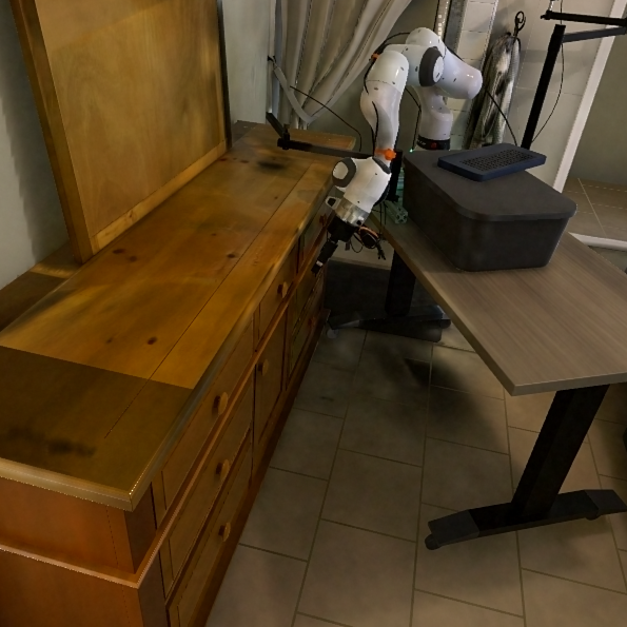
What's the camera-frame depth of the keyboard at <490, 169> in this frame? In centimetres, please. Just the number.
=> 169
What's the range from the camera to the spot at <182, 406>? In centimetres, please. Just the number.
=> 89
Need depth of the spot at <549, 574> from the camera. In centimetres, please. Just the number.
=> 164
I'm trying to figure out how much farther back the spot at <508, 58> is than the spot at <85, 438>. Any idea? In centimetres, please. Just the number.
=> 151
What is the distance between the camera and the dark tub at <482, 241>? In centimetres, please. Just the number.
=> 152
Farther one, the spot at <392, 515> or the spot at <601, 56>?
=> spot at <601, 56>
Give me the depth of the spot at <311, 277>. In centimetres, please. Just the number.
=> 208
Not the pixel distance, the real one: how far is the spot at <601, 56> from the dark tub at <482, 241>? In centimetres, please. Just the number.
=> 140
